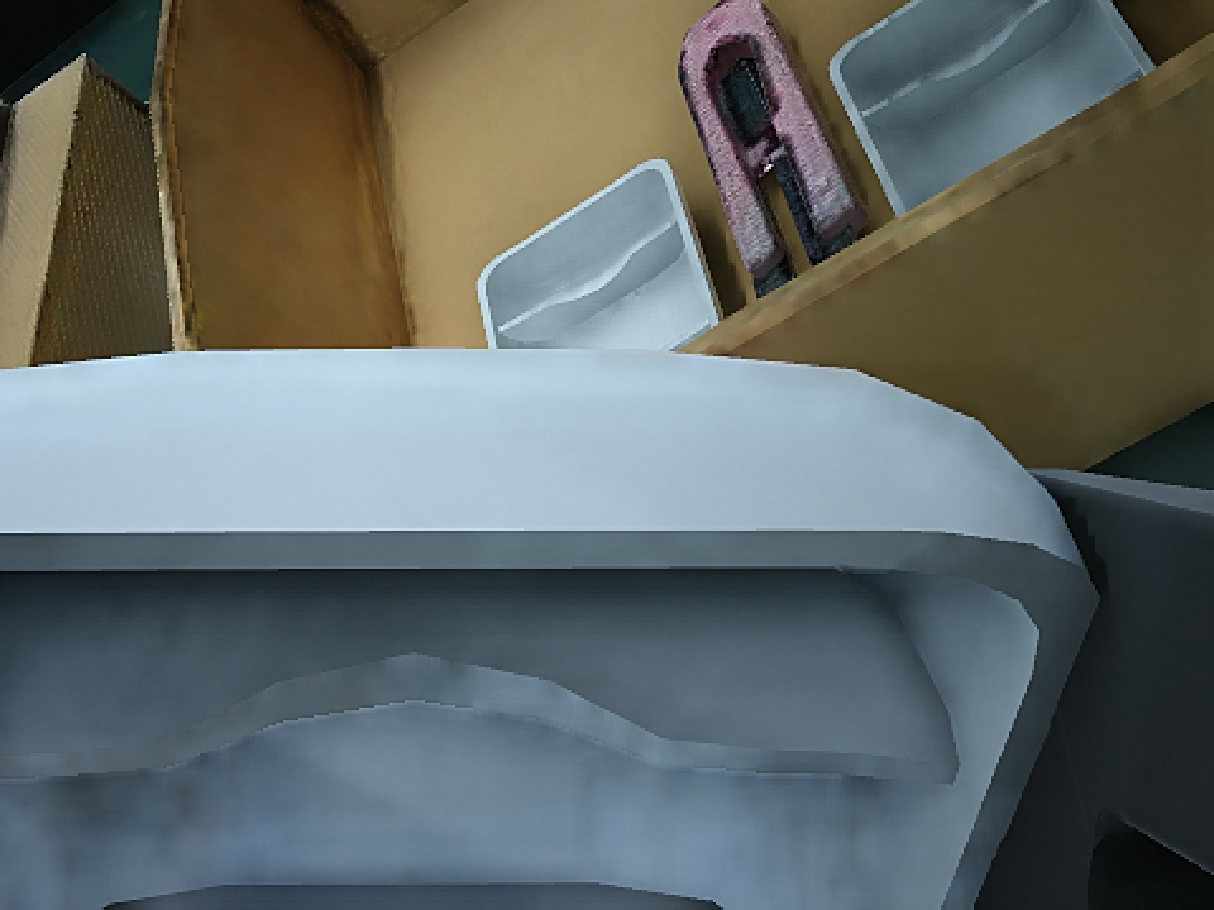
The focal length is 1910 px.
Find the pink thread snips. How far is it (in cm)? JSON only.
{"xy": [744, 112], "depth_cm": 35.0}
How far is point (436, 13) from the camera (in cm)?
43.5
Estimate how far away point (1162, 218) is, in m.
0.232
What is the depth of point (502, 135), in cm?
39.9
